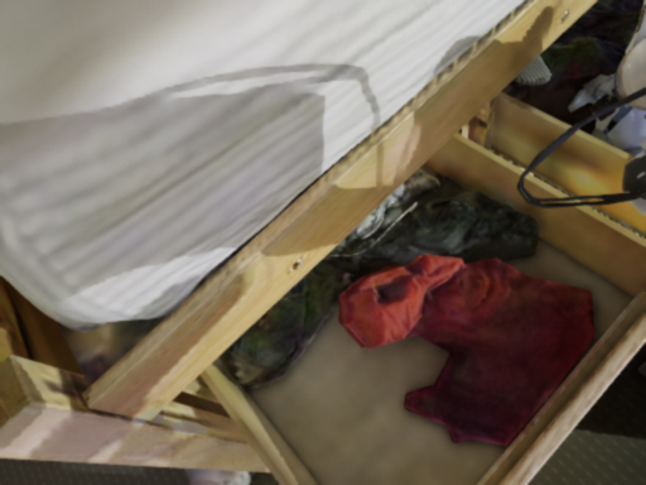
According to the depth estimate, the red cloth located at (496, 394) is 68 cm from the camera.
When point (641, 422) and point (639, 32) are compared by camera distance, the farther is point (641, 422).
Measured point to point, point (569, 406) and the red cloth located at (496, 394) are 16 cm apart.
